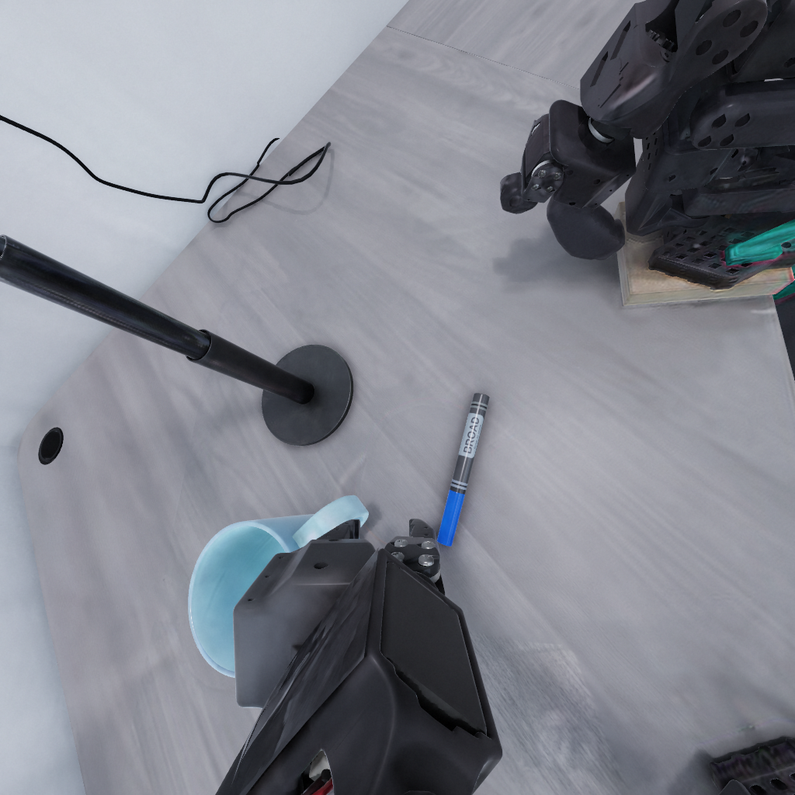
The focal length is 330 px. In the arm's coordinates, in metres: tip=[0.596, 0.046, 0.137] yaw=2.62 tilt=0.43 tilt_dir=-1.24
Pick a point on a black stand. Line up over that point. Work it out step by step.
Black stand: pixel (290, 396)
Where the gripper would land: (431, 510)
Error right in the image ≈ -0.139 m
Error up in the image ≈ 0.112 m
Image right, in the arm's axes = (cos(yaw), sin(yaw)) = (cos(2.62), sin(2.62)) = (-0.867, 0.498)
Image up, in the arm's axes = (-sin(yaw), cos(yaw)) = (-0.498, -0.867)
Move = error right × image right + error up × image up = -0.139 × (-0.867, 0.498) + 0.112 × (-0.498, -0.867) = (0.065, -0.166) m
Goal = tip + move = (0.596, 0.046) + (0.065, -0.166) = (0.661, -0.120) m
Length of the move = √(0.065² + (-0.166)²) = 0.178 m
Lined up already (within 0.02 m)? 0.178 ≥ 0.02, so no
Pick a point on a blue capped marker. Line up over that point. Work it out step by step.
Blue capped marker: pixel (477, 419)
Where the gripper would land: (431, 510)
Error right in the image ≈ 0.048 m
Error up in the image ≈ 0.079 m
Image right, in the arm's axes = (cos(yaw), sin(yaw)) = (cos(2.62), sin(2.62)) = (-0.867, 0.498)
Image up, in the arm's axes = (-sin(yaw), cos(yaw)) = (-0.498, -0.867)
Move = error right × image right + error up × image up = 0.048 × (-0.867, 0.498) + 0.079 × (-0.498, -0.867) = (-0.081, -0.045) m
Goal = tip + move = (0.596, 0.046) + (-0.081, -0.045) = (0.515, 0.001) m
Length of the move = √((-0.081)² + (-0.045)²) = 0.093 m
Lined up already (within 0.02 m)? 0.093 ≥ 0.02, so no
